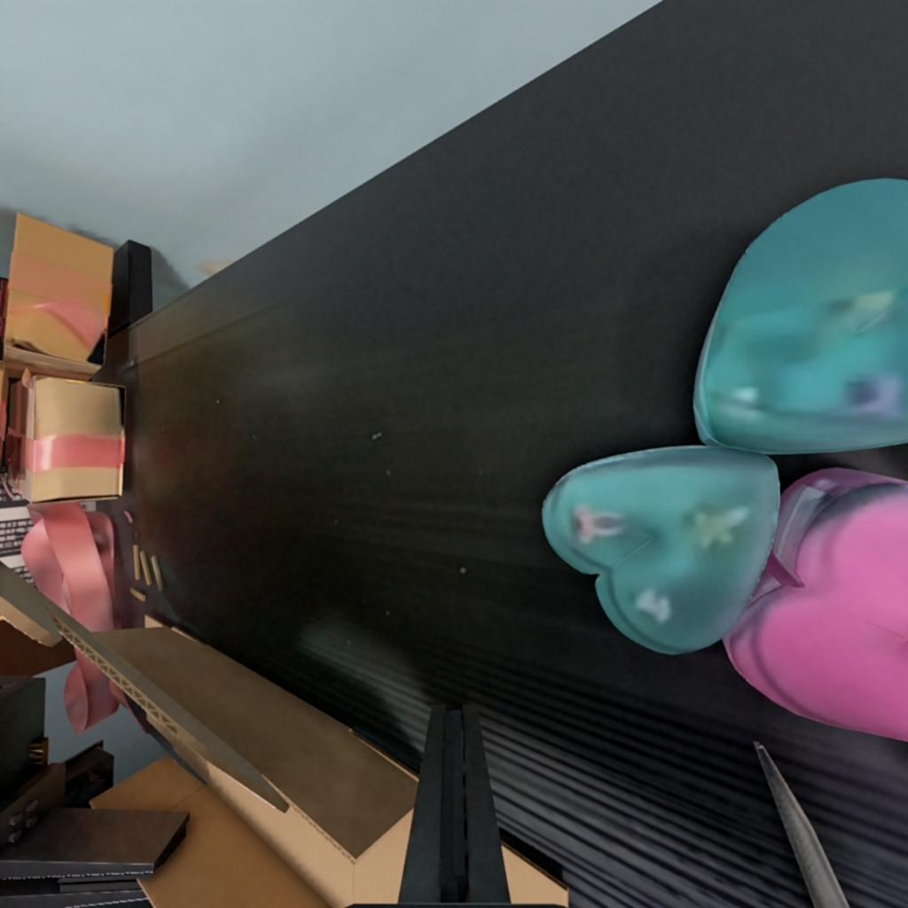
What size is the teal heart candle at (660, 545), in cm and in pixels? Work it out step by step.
Real size: about 4.0 cm
Edges: (660, 448), (660, 652)
Size in the image = 652 - 448 = 204 px
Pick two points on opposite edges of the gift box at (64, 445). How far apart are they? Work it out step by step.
Real size: about 8.7 cm
Edges: (63, 501), (67, 378)
Size in the image = sqrt((67 - 63)^2 + (501 - 378)^2) = 123 px
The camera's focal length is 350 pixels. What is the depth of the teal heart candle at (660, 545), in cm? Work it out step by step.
Depth = focal length * real size / size in the image = 350 * 4.0 / 204 = 6.9 cm
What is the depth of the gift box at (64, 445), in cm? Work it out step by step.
Depth = focal length * real size / size in the image = 350 * 8.7 / 123 = 24.8 cm
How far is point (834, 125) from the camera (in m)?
0.070
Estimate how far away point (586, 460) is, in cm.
9.6
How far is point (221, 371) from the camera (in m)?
0.202
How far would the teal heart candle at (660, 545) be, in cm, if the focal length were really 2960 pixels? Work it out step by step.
Depth = focal length * real size / size in the image = 2960 * 4.0 / 204 = 58.0 cm
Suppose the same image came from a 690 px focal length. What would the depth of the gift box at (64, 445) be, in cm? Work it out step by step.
Depth = focal length * real size / size in the image = 690 * 8.7 / 123 = 48.8 cm
